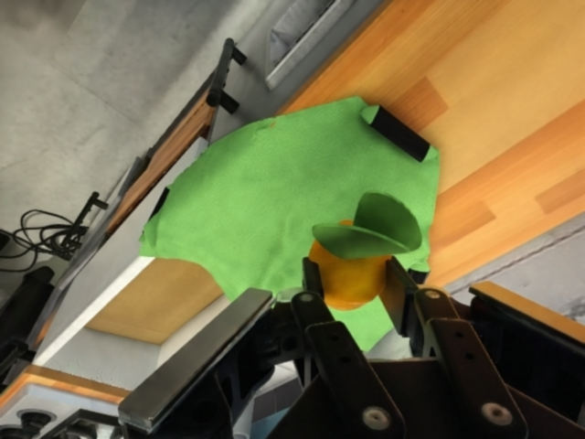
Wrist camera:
[request] From this vantage point, how far off is the oven drawer at [111, 207], in meters? No need to be exact. Use a full sentence.
[reply] The estimated depth of the oven drawer at [111, 207] from the camera is 0.74 m.
[request] I'd like the distance from the camera to the toy carrot at [356, 280]. [meters] No need to be exact. Tell me briefly.
[reply] The depth of the toy carrot at [356, 280] is 0.16 m.
[request] Who is nearer to the camera, the stove knob at [31, 427] or the spot at [503, 119]? Use a full sentence.
[reply] Of the stove knob at [31, 427] and the spot at [503, 119], the one in front from the camera's view is the spot at [503, 119].
[request] Of the two, the spot at [353, 171] and the spot at [459, 370], which is closest to the camera? Use a full sentence.
[reply] Depth-wise, of the spot at [353, 171] and the spot at [459, 370], the nearer is the spot at [459, 370].
[request] What depth would a depth sensor at the camera report for the spot at [304, 123], in meters? No need to be exact. Tell me briefly.
[reply] The spot at [304, 123] is at a depth of 0.23 m.
[request] Which object lies further away from the lens, the spot at [451, 156] or the spot at [302, 3]? Use a full sentence.
[reply] Depth comparison of the spot at [451, 156] and the spot at [302, 3]: the farther is the spot at [302, 3].
[request] camera to the spot at [479, 126] distance pls
[meters] No need to be exact. Use a full sentence.
[reply] Measured from the camera, the spot at [479, 126] is 0.24 m away.
